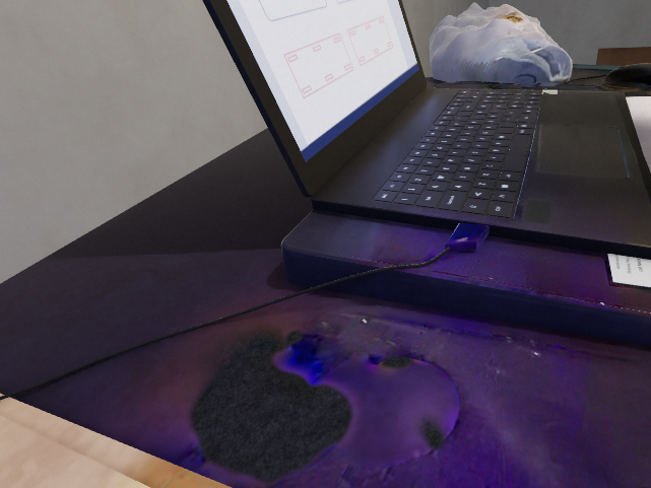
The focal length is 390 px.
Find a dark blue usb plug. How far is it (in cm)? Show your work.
Location: (468, 238)
Edges: (450, 237), (485, 237)
Span in pixels = 485 - 450 = 35 px
Physical span: about 2.5 cm
Distance from the camera = focal length * physical span / span in pixels = 390 * 2.5 / 35 = 27.9 cm
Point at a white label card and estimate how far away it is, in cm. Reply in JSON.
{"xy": [626, 272], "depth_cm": 24.1}
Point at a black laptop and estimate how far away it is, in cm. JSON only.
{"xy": [333, 129], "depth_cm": 36.8}
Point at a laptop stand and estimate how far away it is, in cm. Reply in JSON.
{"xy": [549, 280], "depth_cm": 24.4}
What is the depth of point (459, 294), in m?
0.254
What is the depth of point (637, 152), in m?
0.351
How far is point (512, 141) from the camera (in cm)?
39.6
